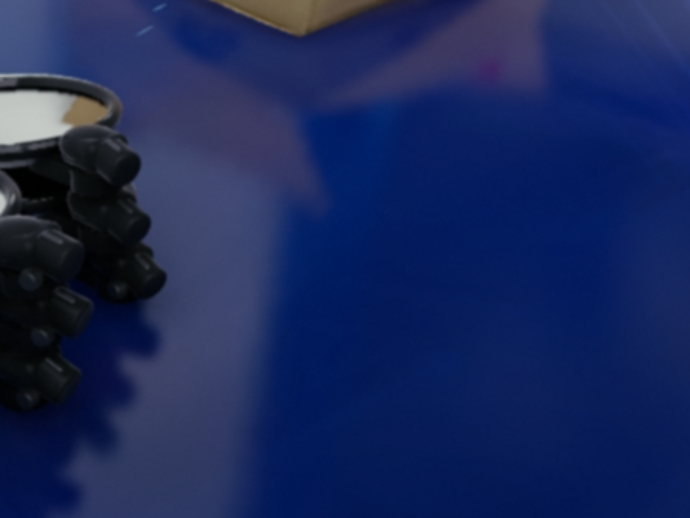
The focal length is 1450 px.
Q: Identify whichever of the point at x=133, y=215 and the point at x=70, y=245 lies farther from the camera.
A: The point at x=133, y=215
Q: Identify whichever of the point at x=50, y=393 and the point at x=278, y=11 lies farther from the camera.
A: The point at x=278, y=11
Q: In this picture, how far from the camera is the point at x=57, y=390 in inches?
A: 16.6 inches
